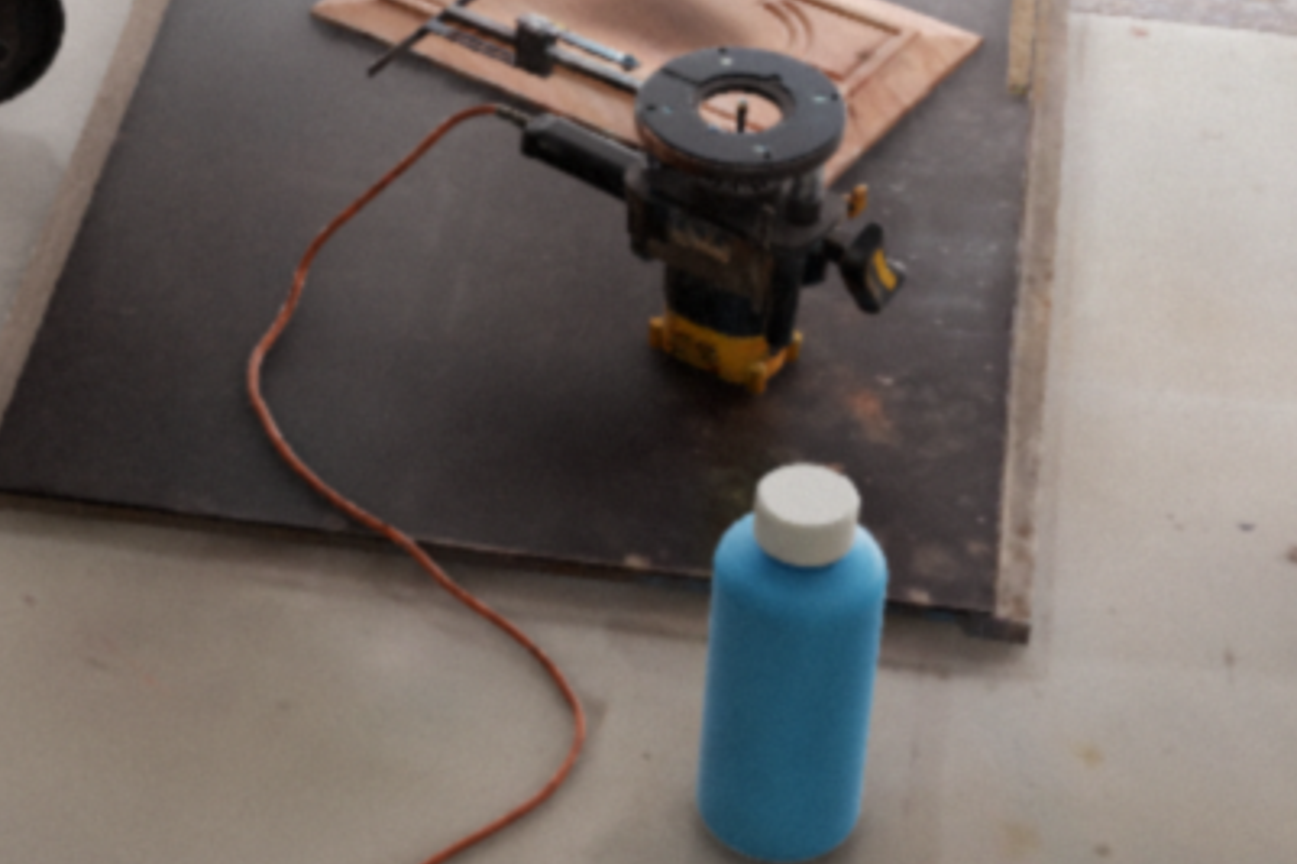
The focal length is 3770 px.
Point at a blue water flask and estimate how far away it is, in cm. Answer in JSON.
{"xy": [771, 668], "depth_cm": 245.1}
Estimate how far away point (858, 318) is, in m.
3.001
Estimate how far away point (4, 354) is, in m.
2.984
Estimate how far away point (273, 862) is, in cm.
257.1
